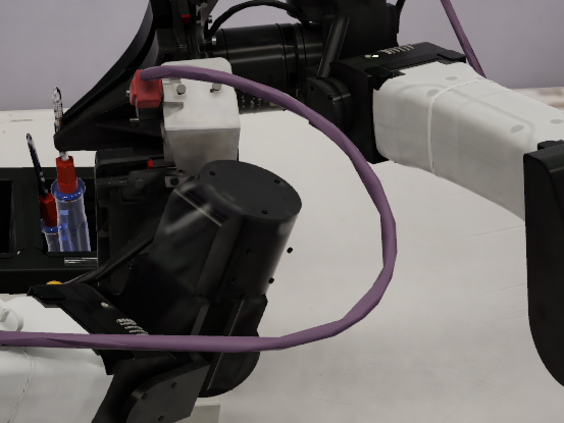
<question>how far away is the spot at pixel (x=117, y=305) from the camera in this shot
Report lengths in metres.</question>
<answer>It's 1.00 m away.</answer>
<question>What is the distance between the spot at pixel (x=117, y=305) and the spot at pixel (x=442, y=249), measured point to point (metres)?</question>
<answer>They're about 0.60 m apart.</answer>
<question>Depth comparison between the spot at pixel (x=359, y=67) and the spot at pixel (x=341, y=179): which is farther?</question>
<answer>the spot at pixel (x=341, y=179)</answer>
<question>How far does the spot at pixel (x=442, y=249) lie from the point of view of this shot (metres)?</question>
<answer>Depth: 1.55 m.</answer>
